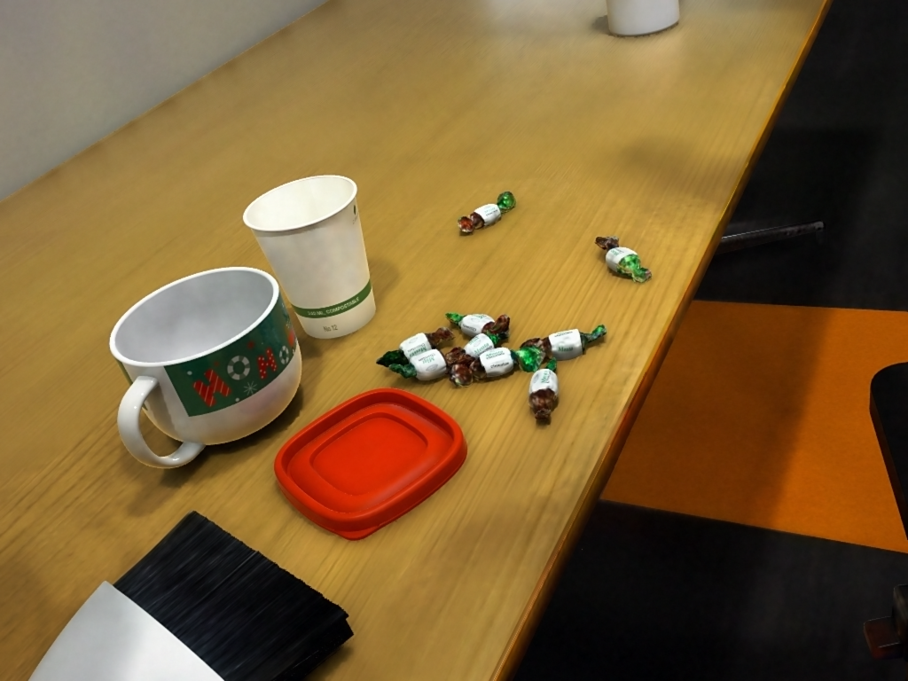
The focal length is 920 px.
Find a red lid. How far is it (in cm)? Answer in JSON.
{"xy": [363, 489], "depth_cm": 57.2}
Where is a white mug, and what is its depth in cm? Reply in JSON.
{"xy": [226, 385], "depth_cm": 60.0}
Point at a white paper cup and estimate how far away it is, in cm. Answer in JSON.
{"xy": [337, 286], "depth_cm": 70.8}
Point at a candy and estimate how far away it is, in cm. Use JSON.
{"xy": [560, 340], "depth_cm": 64.4}
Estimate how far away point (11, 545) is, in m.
0.609
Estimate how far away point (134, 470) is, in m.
0.648
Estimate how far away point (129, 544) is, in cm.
58.5
